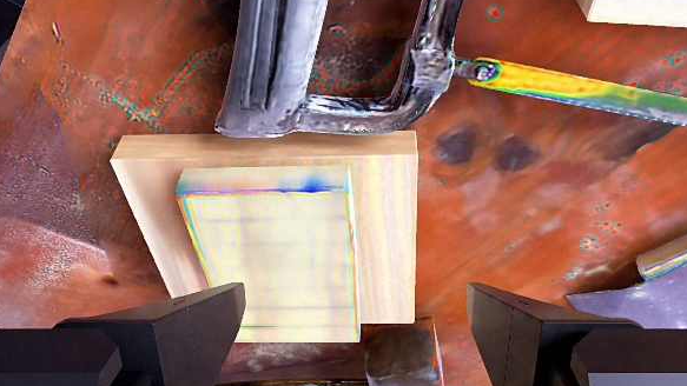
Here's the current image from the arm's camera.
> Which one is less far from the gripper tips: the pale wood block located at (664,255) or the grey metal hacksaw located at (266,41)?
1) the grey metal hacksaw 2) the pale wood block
1)
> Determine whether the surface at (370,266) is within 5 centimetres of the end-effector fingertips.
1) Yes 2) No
2)
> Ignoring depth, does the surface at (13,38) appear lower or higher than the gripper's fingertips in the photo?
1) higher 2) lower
1)
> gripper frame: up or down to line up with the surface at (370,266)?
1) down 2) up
1)
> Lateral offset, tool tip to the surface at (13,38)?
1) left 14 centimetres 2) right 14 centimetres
1)
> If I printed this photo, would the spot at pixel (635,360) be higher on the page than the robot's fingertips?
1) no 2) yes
1)
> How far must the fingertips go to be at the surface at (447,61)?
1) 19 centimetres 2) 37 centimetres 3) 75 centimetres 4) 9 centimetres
4)
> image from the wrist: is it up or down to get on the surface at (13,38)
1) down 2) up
2)
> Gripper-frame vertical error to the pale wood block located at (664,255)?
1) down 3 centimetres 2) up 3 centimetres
1)
